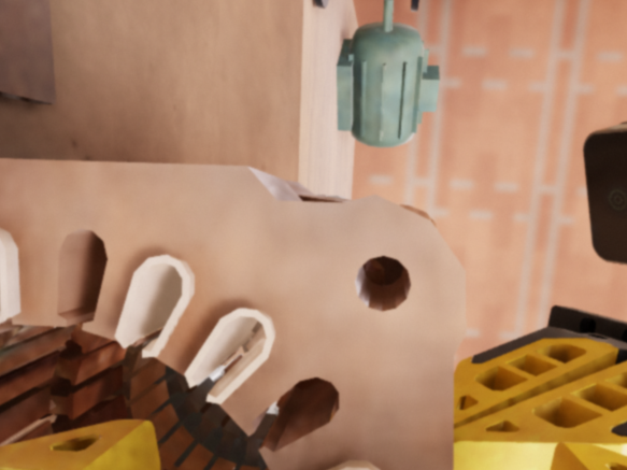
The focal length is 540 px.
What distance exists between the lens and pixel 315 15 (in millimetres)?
677

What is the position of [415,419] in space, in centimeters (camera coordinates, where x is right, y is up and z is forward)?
(1.3, -2.4, 6.8)

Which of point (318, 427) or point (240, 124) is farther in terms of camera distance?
point (240, 124)

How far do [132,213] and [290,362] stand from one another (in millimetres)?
28

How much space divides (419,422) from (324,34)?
75.4 cm

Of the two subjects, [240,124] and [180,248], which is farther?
[240,124]

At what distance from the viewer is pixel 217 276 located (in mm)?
71

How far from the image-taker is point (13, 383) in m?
0.125

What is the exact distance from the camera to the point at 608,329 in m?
0.166

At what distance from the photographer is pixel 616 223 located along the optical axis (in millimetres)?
158

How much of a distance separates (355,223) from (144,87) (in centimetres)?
18.1

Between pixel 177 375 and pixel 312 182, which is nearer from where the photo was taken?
pixel 177 375

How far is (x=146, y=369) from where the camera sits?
0.633 feet

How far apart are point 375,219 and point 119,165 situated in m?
0.033

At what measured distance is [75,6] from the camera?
176 mm

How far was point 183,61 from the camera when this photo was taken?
0.859 feet

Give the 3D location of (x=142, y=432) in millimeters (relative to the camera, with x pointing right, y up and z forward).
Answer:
(-28, -33, 91)
